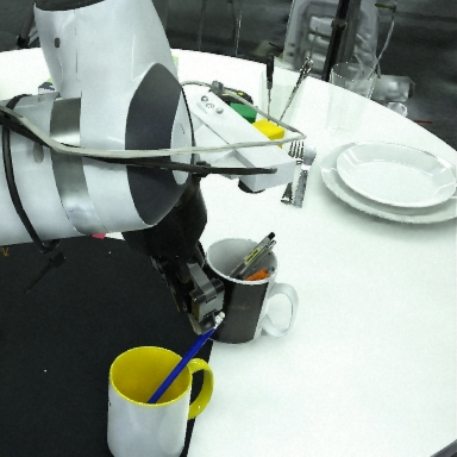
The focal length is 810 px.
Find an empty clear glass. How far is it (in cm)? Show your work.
Pixel: (351, 76)
Opposite edges: (342, 140), (355, 63)
Span in pixels = √((355 − 342)² + (140 − 63)²) = 78 px
Physical span ≈ 13.7 cm
Depth = focal length × physical span / span in pixels = 810 × 13.7 / 78 = 142.3 cm
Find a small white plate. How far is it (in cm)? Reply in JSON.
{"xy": [386, 174], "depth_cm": 131.9}
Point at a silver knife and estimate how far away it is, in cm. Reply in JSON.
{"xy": [308, 161], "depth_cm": 136.8}
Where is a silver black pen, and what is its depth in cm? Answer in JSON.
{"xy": [268, 249], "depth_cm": 96.5}
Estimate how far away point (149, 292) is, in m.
1.05
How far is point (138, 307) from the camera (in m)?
1.03
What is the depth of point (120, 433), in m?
0.80
